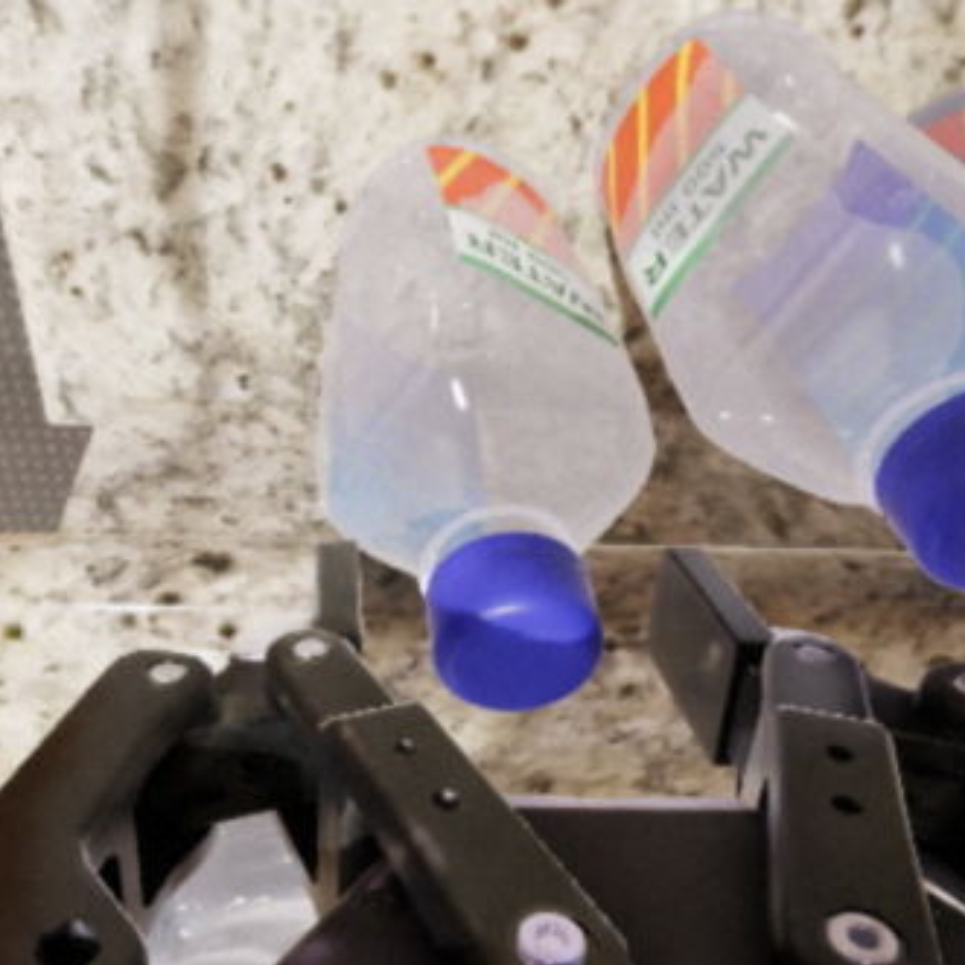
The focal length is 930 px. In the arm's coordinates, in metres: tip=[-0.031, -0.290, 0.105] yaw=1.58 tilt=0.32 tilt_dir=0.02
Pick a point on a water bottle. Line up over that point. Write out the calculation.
Water bottle: at (491, 427)
Going straight down, the gripper lands at: (441, 232)
Error right in the image ≈ -0.002 m
Error up in the image ≈ 0.019 m (as if seen from straight overhead; perspective puts the point's pixel below the landing spot)
Image right, in the arm's axes = (cos(yaw), sin(yaw)) = (cos(1.58), sin(1.58)) = (-0.009, 1.000)
Image up, in the arm's axes = (-sin(yaw), cos(yaw)) = (-1.000, -0.009)
Move = error right × image right + error up × image up = -0.002 × (-0.009, 1.000) + 0.019 × (-1.000, -0.009) = (-0.019, -0.002) m
New position = tip + move = (-0.031, -0.290) + (-0.019, -0.002) = (-0.050, -0.292) m
Length of the move = √((-0.019)² + (-0.002)²) = 0.019 m
Lined up to begin with (within 0.02 m)? 0.019 < 0.02, so yes
